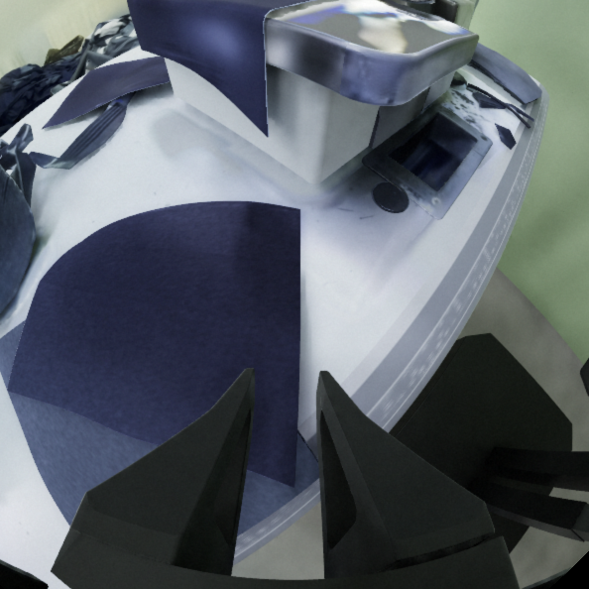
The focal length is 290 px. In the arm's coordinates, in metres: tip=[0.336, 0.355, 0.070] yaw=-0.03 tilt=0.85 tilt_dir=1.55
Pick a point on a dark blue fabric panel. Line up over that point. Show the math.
Dark blue fabric panel: pixel (233, 49)
Going straight down, the gripper lands at: (285, 384)
Offset right in the picture ≈ -0.029 m
Offset up in the picture ≈ 0.130 m
Picture right, in the arm's axes = (cos(yaw), sin(yaw)) = (cos(-0.03), sin(-0.03)) = (1.000, -0.030)
Picture up, in the arm's axes = (-sin(yaw), cos(yaw)) = (0.030, 1.000)
Move = offset right × picture right + offset up × picture up = -0.029 × (1.000, -0.030) + 0.130 × (0.030, 1.000) = (-0.025, 0.131) m
Target = tip + move = (0.336, 0.355) + (-0.025, 0.131) = (0.311, 0.486) m
Length of the move = √((-0.025)² + 0.131²) = 0.133 m
Lined up to begin with (within 0.02 m)? 0.133 ≥ 0.02, so no
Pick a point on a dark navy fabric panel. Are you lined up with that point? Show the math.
Dark navy fabric panel: pixel (168, 281)
Going straight down, the gripper lands at: (285, 384)
Offset right in the picture ≈ -0.066 m
Offset up in the picture ≈ 0.049 m
Picture right, in the arm's axes = (cos(yaw), sin(yaw)) = (cos(-0.03), sin(-0.03)) = (1.000, -0.030)
Picture up, in the arm's axes = (-sin(yaw), cos(yaw)) = (0.030, 1.000)
Move = offset right × picture right + offset up × picture up = -0.066 × (1.000, -0.030) + 0.049 × (0.030, 1.000) = (-0.065, 0.051) m
Target = tip + move = (0.336, 0.355) + (-0.065, 0.051) = (0.271, 0.406) m
Length of the move = √((-0.065)² + 0.051²) = 0.083 m
Lined up (within 0.02 m)? 0.083 ≥ 0.02, so no
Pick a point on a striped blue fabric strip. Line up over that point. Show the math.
Striped blue fabric strip: pixel (44, 161)
Going straight down, the gripper lands at: (285, 384)
Offset right in the picture ≈ -0.217 m
Offset up in the picture ≈ 0.149 m
Picture right, in the arm's axes = (cos(yaw), sin(yaw)) = (cos(-0.03), sin(-0.03)) = (1.000, -0.030)
Picture up, in the arm's axes = (-sin(yaw), cos(yaw)) = (0.030, 1.000)
Move = offset right × picture right + offset up × picture up = -0.217 × (1.000, -0.030) + 0.149 × (0.030, 1.000) = (-0.213, 0.156) m
Target = tip + move = (0.336, 0.355) + (-0.213, 0.156) = (0.123, 0.511) m
Length of the move = √((-0.213)² + 0.156²) = 0.264 m
Lined up to begin with (within 0.02 m)? 0.264 ≥ 0.02, so no
